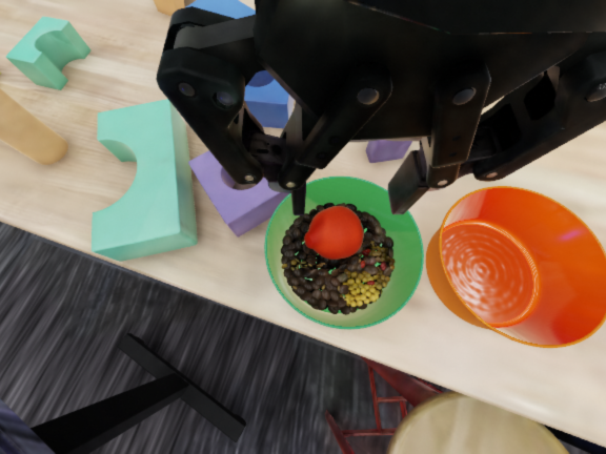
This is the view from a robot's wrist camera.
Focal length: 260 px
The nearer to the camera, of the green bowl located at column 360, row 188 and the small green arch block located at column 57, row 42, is the green bowl.
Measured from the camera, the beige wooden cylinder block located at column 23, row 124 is 24cm away.
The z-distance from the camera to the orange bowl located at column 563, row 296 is 22cm.
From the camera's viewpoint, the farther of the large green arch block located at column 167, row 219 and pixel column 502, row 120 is the large green arch block located at column 167, row 219.
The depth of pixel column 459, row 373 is 22cm.
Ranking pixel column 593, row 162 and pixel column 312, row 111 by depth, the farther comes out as pixel column 593, row 162.
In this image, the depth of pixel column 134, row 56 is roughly 34cm.
